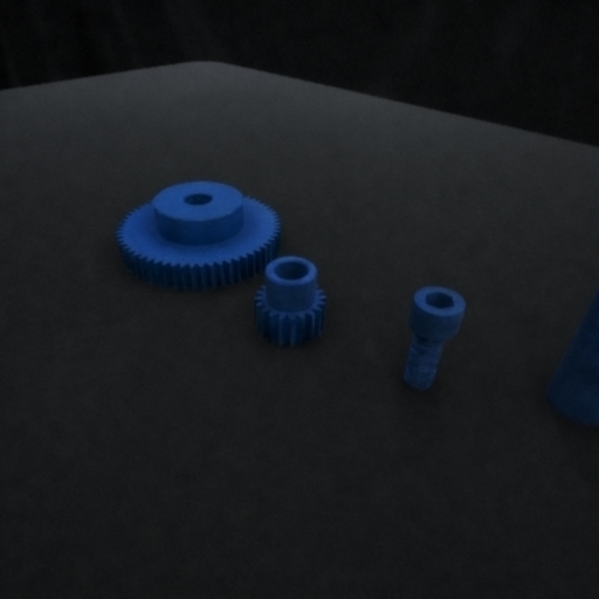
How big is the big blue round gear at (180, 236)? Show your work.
Actual size ~ 6.0 cm
Endpoints: (116, 236), (280, 236)
Apparent size = 280 - 116 = 164 px
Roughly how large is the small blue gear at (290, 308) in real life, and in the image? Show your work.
Actual size ~ 2.7 cm
Endpoints: (290, 256), (290, 346)
Apparent size = 346 - 256 = 90 px
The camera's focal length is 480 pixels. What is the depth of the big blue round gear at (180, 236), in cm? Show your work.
Distance from the camera = focal length * actual size / apparent size = 480 * 6.0 / 164 = 17.6 cm
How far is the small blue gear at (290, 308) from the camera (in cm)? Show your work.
Distance from the camera = focal length * actual size / apparent size = 480 * 2.7 / 90 = 14.4 cm
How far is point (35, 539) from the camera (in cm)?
9.6
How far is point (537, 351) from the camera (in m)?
0.147
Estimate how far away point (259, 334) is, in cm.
14.9
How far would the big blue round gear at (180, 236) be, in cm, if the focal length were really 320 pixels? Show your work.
Distance from the camera = focal length * actual size / apparent size = 320 * 6.0 / 164 = 11.7 cm
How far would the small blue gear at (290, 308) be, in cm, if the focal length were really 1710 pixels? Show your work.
Distance from the camera = focal length * actual size / apparent size = 1710 * 2.7 / 90 = 51.3 cm
